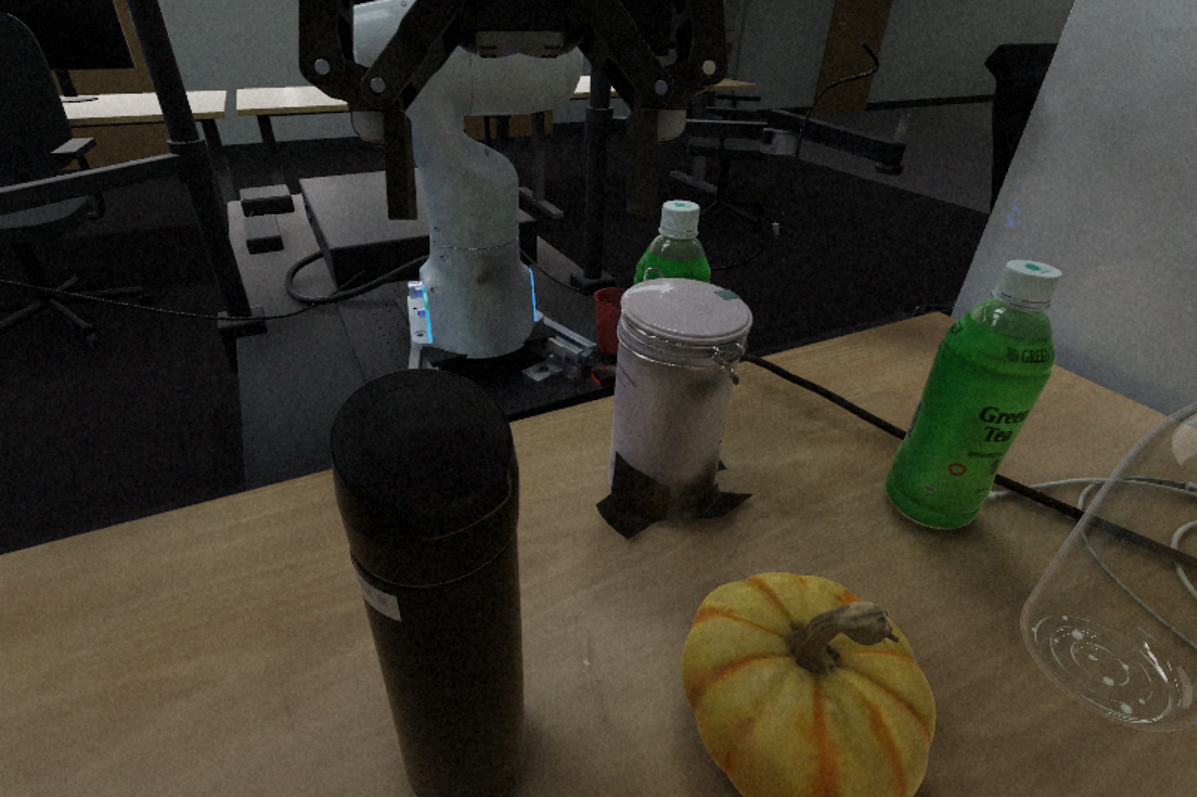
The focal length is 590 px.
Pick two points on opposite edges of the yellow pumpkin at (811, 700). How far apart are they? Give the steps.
Real size ~ 11.9 cm
Endpoints: (707, 750), (912, 652)
Size in pixels = sqrt((912 - 707)**2 + (750 - 652)**2) = 227 px
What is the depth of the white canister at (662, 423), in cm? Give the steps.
Real size ~ 8.5 cm
Endpoints: (612, 411), (723, 438)
Size in pixels = sqrt((723 - 612)**2 + (438 - 411)**2) = 114 px
Depth = focal length * real size / size in pixels = 590 * 8.5 / 114 = 44.0 cm
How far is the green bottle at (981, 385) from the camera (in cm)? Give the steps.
Real size ~ 18.3 cm
Endpoints: (914, 521), (1025, 300)
Size in pixels = sqrt((1025 - 914)**2 + (521 - 300)**2) = 247 px
Depth = focal length * real size / size in pixels = 590 * 18.3 / 247 = 43.7 cm
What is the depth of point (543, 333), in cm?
79.5
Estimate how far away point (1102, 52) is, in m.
0.60
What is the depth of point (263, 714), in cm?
33.4
